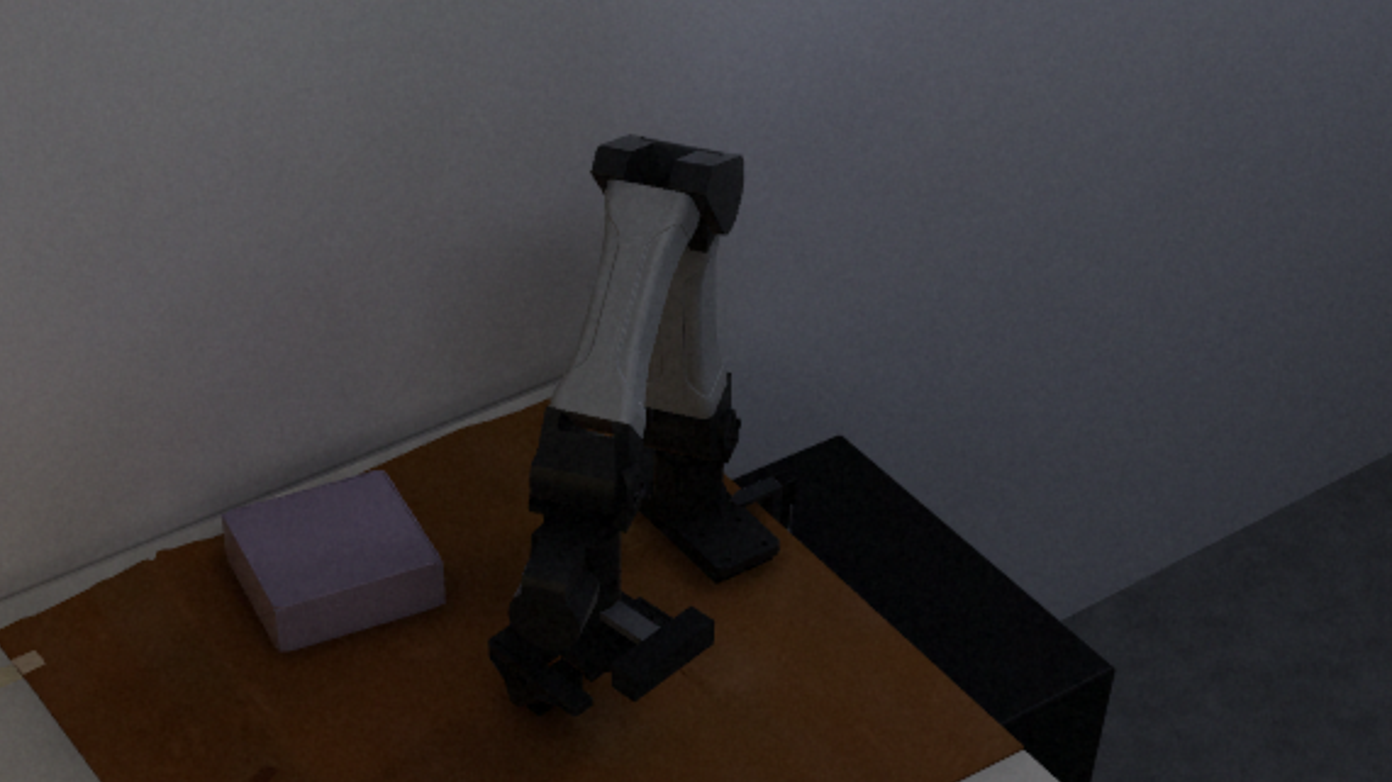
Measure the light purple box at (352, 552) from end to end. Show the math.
Actual size ≈ 16.5 cm
Edge pixels: (241, 586), (424, 531)
Apparent size = √((424 - 241)² + (586 - 531)²) = 191 px
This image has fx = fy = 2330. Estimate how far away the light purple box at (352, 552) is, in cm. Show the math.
Distance from the camera = focal length · actual size / apparent size = 2330 · 16.5 / 191 = 201.3 cm
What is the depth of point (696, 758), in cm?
191.4
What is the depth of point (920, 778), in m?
1.905
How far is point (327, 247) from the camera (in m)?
2.016
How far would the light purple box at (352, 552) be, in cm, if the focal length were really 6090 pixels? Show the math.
Distance from the camera = focal length · actual size / apparent size = 6090 · 16.5 / 191 = 526.1 cm
